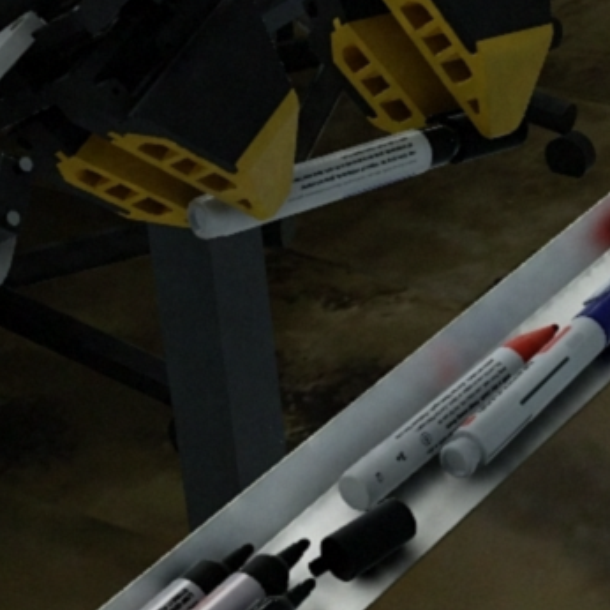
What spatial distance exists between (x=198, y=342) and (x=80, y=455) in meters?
1.14

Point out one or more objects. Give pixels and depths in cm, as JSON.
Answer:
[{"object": "black cap", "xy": [371, 545], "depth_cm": 79.1}]

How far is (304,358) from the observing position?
8.302 feet

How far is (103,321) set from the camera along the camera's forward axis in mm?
2640

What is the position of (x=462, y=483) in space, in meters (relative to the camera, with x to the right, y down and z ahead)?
(0.055, 0.062, 0.838)

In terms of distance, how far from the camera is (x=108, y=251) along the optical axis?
2.58 metres

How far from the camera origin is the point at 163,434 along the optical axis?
2.43 meters

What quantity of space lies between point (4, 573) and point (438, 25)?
1515mm

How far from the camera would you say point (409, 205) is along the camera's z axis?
280.9 centimetres

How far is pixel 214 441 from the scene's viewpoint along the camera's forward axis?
131.8cm

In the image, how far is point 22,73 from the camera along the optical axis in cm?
72.5

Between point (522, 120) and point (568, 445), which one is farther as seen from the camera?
point (568, 445)

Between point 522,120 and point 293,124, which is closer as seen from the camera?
point 293,124

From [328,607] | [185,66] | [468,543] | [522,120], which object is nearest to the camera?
[185,66]

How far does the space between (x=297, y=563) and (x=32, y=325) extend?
5.404ft

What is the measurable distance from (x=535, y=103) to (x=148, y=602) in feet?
6.83

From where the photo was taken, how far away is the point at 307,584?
0.78 meters

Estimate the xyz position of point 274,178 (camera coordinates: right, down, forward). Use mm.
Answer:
(-10, -39, 756)
